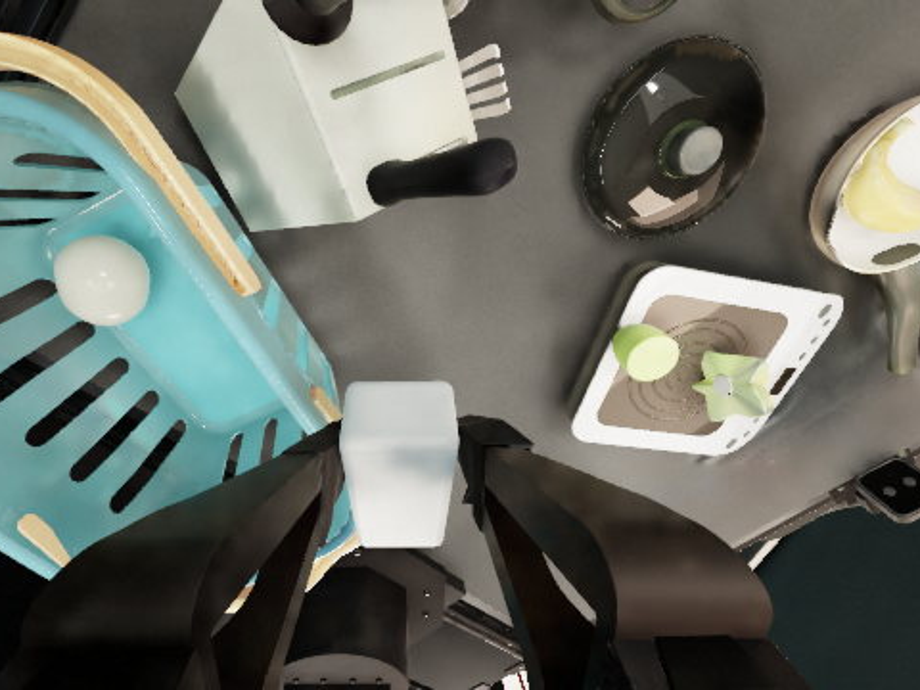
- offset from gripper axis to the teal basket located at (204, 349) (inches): 5.8 left and 1.6 down
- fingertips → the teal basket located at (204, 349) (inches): 9.2
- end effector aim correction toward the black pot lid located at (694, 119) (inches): 6.8 right and 4.3 up
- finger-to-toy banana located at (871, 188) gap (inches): 14.0
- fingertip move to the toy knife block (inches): 0.5 left, 3.9 up and 1.8 forward
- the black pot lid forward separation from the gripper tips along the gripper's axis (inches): 6.5
